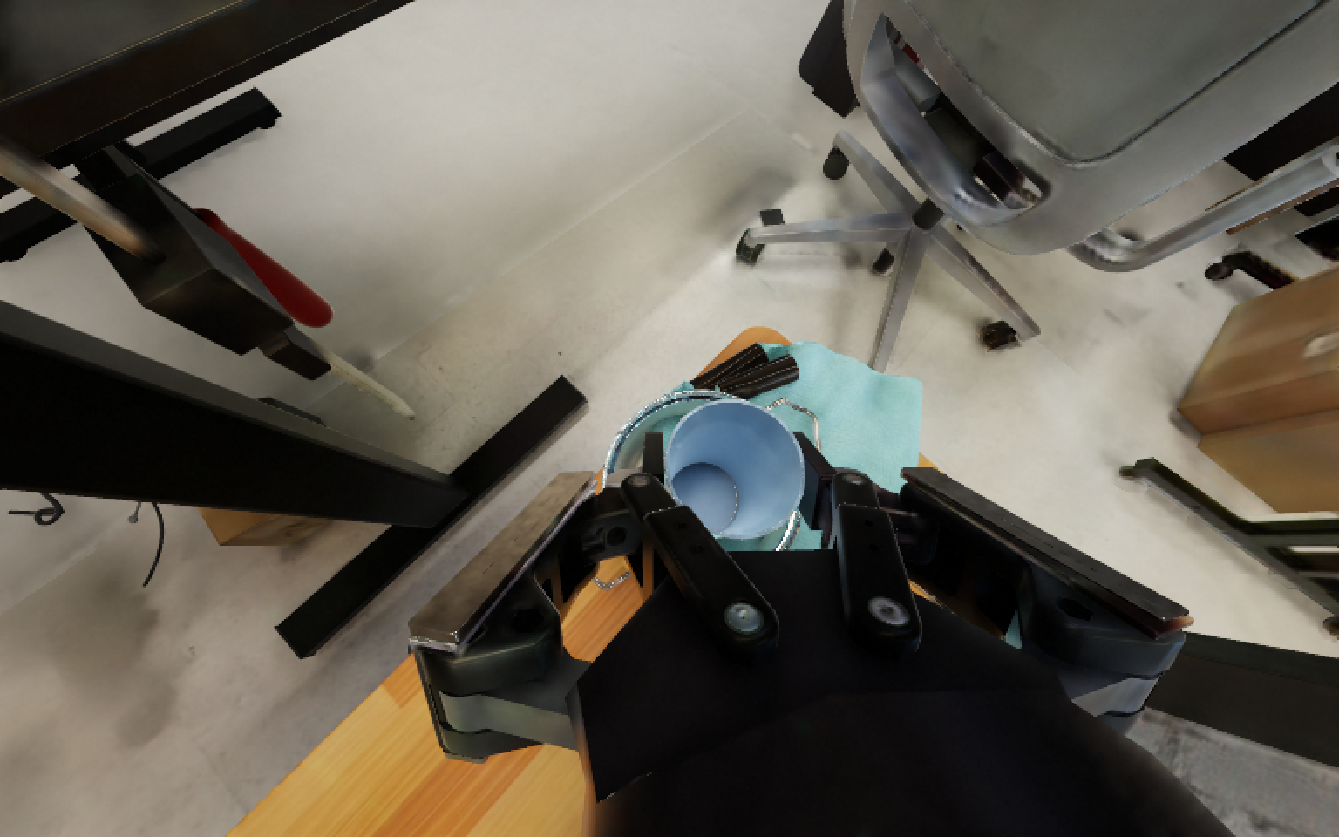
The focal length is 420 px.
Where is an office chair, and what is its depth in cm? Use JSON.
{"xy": [1162, 95], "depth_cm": 37.2}
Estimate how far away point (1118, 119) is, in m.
0.398
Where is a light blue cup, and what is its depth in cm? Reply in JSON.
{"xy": [752, 487], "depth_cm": 18.8}
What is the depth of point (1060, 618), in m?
0.077
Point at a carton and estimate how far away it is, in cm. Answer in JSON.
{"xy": [1282, 354], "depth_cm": 86.2}
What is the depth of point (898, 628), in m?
0.070
